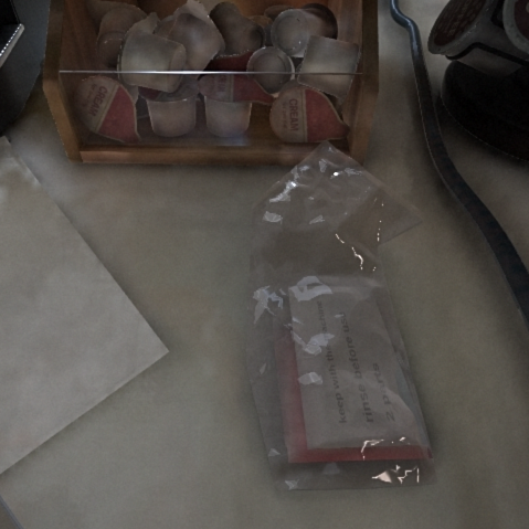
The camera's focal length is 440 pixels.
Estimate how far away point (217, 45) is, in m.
0.258
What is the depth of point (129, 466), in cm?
14.0
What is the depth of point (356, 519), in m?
0.129
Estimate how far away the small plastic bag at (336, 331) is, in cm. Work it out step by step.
Physical size ≈ 13.6 cm
Endpoints: (327, 140), (345, 489)
Size in the image = √((345 − 327)² + (489 − 140)²) = 349 px
Depth = focal length × physical size ÷ size in the image = 440 × 13.6 ÷ 349 = 17.1 cm
